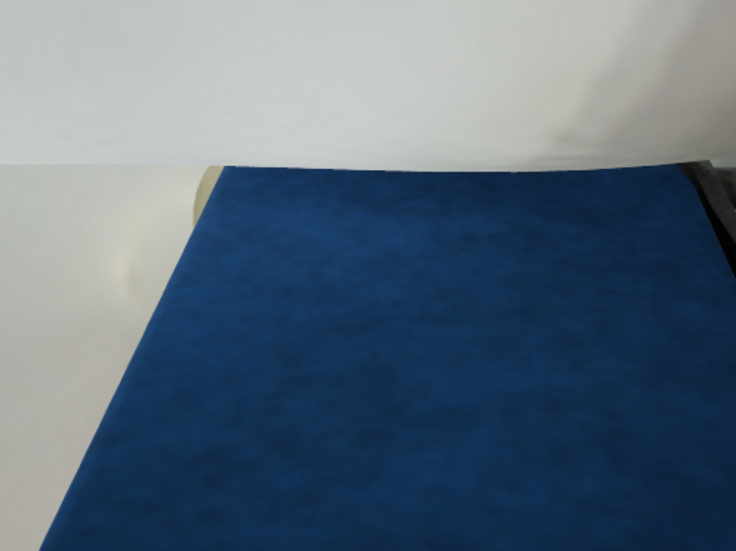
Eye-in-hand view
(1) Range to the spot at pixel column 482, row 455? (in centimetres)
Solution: Approx. 11.5 centimetres
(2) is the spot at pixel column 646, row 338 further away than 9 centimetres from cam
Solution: Yes
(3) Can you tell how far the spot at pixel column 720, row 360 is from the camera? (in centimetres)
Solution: Approx. 12.8 centimetres
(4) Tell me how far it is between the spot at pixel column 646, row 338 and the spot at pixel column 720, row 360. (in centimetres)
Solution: Approx. 0.9 centimetres
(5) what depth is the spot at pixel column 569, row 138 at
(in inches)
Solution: Approx. 5.6 inches
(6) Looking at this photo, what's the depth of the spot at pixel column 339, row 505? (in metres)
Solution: Approx. 0.110 metres
